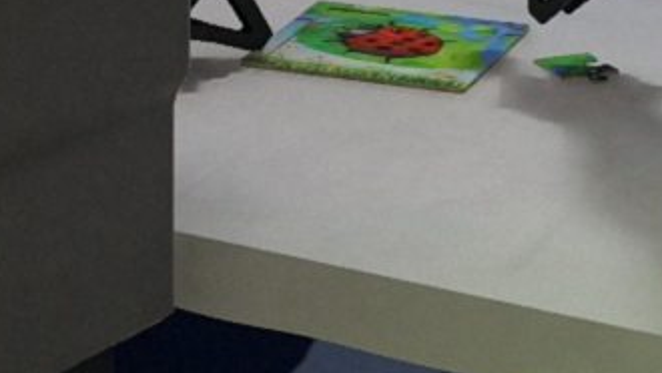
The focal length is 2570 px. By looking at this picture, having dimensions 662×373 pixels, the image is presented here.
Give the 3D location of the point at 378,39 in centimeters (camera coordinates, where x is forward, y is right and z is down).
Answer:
(166.9, 3.1, -9.6)

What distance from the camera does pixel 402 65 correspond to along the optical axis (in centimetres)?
161.7

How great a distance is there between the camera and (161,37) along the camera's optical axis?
1.19 m

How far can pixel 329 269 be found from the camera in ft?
4.31

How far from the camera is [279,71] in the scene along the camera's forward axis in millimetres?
1612

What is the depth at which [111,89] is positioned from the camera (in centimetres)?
116.3

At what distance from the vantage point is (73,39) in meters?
1.13

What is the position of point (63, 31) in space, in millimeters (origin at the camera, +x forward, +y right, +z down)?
(1125, -116, -68)

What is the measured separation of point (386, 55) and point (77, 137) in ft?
1.64

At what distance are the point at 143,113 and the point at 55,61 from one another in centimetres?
8.6

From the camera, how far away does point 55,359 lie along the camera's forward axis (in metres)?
1.19

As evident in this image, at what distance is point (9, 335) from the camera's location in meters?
1.16

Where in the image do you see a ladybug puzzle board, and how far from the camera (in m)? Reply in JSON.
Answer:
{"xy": [325, 15], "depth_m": 1.725}
